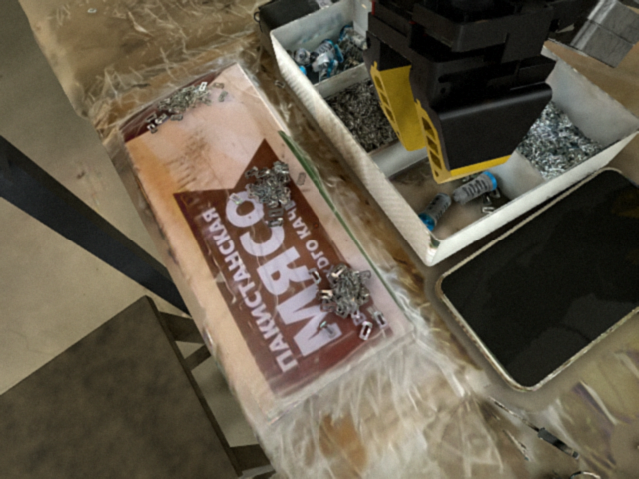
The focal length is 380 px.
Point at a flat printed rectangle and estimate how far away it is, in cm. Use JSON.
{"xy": [249, 312], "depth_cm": 27.7}
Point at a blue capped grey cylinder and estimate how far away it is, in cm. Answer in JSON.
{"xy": [484, 182], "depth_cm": 28.4}
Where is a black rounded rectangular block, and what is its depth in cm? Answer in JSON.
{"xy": [506, 292], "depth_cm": 25.6}
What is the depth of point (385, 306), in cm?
26.3
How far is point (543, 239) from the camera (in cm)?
26.9
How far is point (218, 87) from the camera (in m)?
0.365
